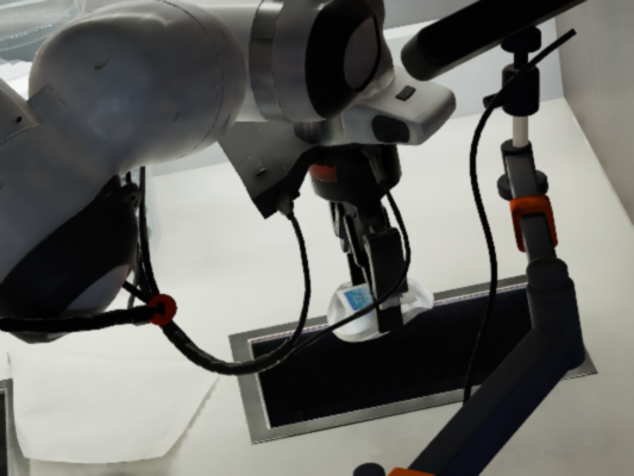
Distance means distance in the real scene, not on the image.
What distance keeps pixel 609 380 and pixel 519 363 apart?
1.857 feet

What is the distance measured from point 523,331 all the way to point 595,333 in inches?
4.94

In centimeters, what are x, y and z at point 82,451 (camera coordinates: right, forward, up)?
(-19.2, 215.0, -17.5)

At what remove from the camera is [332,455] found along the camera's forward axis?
209.5 centimetres

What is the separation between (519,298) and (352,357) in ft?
0.51

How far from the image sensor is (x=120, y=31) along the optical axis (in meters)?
1.65

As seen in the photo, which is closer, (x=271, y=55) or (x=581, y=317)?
(x=271, y=55)

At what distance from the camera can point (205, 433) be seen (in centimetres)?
215.4

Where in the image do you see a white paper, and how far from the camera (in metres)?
[51, 430], 2.175 metres

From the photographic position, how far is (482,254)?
2359 mm

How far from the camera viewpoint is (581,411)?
209.6 cm

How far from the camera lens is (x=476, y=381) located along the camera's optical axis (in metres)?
2.55

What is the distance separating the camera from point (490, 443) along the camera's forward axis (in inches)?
60.46

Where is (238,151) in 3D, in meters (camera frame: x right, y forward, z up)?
(-0.063, 2.094, 0.069)

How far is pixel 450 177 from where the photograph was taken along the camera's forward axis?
250.7 centimetres

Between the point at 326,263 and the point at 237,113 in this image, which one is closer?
the point at 237,113

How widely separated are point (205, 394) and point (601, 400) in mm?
337

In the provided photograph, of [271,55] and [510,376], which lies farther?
[271,55]
